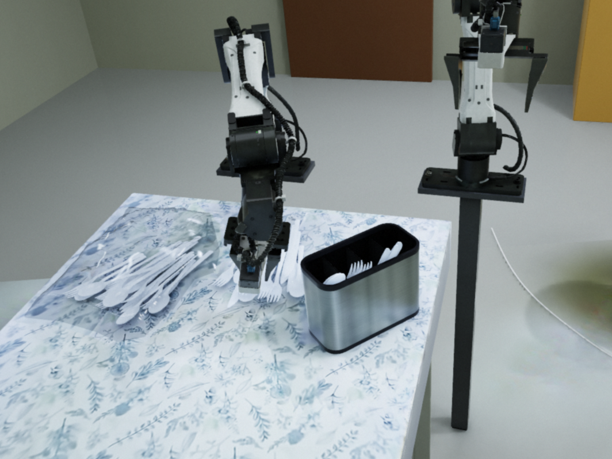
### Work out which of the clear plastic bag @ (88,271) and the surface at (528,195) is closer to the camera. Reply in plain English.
Going with the clear plastic bag @ (88,271).

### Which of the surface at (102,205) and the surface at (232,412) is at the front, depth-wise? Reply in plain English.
Going with the surface at (232,412).

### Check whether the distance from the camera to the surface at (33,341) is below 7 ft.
yes

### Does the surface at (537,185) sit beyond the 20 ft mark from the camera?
no

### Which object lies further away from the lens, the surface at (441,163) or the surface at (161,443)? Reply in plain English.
The farther one is the surface at (441,163).

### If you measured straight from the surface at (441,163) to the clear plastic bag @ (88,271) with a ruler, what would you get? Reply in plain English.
Best guess: 6.7 ft.

